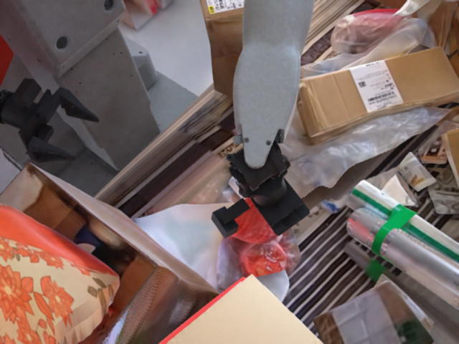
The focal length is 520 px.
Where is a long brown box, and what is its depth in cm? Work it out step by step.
Position in the image: (341, 99)
Edge pixels: (302, 108), (454, 71)
Size in pixels = √((454 − 302)² + (108 − 71)²) = 156 px
Real size ≈ 31.5 cm
Depth = focal length × real size / size in pixels = 520 × 31.5 / 156 = 105.0 cm
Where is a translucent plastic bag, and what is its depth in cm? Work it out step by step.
Position in the image: (355, 33)
Edge pixels: (330, 40), (411, 18)
Size in pixels = √((411 − 330)² + (40 − 18)²) = 84 px
Real size ≈ 18.5 cm
Depth = focal length × real size / size in pixels = 520 × 18.5 / 84 = 114.5 cm
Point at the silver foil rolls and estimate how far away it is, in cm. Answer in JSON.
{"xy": [409, 242], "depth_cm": 87.6}
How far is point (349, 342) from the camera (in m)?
0.75
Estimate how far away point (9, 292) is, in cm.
56.7
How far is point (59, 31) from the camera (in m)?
0.94
